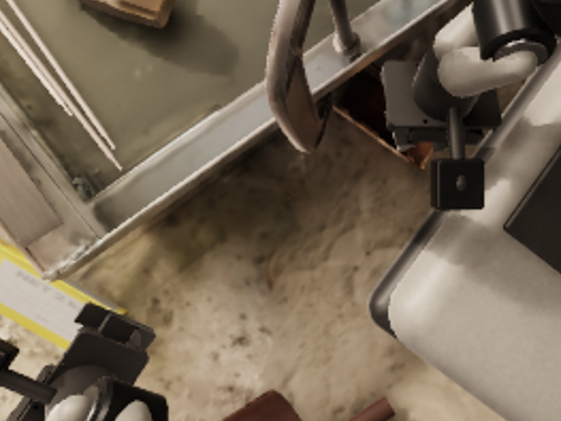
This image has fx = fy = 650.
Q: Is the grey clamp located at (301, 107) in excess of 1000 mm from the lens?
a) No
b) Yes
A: a)
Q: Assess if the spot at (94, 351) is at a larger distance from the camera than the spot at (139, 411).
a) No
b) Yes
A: b)
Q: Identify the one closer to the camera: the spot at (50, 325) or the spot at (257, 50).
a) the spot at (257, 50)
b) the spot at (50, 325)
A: a)
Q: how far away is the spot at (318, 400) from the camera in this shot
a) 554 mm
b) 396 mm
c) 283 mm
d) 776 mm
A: d)
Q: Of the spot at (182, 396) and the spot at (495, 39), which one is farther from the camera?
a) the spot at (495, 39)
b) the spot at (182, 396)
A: b)
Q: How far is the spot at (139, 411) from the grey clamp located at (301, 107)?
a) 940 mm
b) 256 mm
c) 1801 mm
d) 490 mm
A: b)
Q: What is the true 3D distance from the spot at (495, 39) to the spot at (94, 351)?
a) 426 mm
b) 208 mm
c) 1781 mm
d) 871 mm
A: a)
